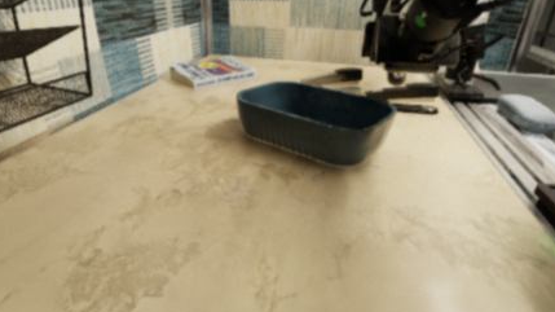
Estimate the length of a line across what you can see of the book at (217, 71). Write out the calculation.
Actual size ≈ 22.0 cm
Edges: (170, 77), (253, 67)
Apparent size = √((253 - 170)² + (77 - 67)²) = 84 px
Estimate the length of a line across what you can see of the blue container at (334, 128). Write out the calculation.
Actual size ≈ 23.3 cm
Edges: (236, 105), (385, 139)
Apparent size = √((385 - 236)² + (139 - 105)²) = 153 px
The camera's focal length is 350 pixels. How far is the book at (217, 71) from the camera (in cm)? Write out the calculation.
Depth = focal length × actual size / apparent size = 350 × 22.0 / 84 = 91.7 cm
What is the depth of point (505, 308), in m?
0.293
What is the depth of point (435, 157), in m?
0.546
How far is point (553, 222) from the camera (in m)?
0.406
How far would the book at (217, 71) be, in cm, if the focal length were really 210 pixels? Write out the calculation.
Depth = focal length × actual size / apparent size = 210 × 22.0 / 84 = 55.0 cm
